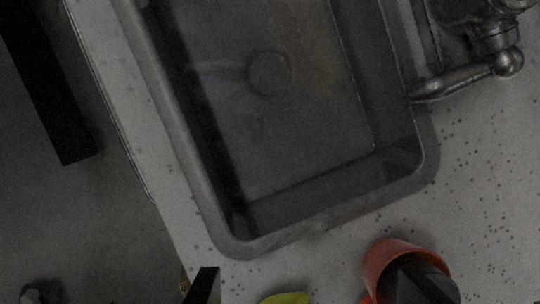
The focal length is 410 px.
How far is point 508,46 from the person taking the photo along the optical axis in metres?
0.26

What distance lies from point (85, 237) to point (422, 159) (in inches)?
28.93

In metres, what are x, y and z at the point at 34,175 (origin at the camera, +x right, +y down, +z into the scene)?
(-0.461, 0.046, 0.805)

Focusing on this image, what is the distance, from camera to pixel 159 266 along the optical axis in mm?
868

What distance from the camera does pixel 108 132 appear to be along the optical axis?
2.675 ft

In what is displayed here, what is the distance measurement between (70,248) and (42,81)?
1.107 ft

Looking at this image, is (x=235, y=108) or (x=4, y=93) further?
(x=4, y=93)

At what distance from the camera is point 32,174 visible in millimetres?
804

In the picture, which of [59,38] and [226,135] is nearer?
[226,135]

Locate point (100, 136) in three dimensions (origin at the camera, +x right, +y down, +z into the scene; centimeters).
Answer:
(-33.6, -3.0, 81.4)

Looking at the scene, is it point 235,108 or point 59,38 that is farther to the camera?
point 59,38

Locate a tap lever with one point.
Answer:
(498, 48)

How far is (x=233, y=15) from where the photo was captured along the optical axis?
34.5 centimetres

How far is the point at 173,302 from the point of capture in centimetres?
88.4

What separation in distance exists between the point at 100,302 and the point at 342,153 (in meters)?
0.30

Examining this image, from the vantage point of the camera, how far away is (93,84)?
0.80 m

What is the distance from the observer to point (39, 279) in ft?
2.73

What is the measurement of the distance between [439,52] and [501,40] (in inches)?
1.65
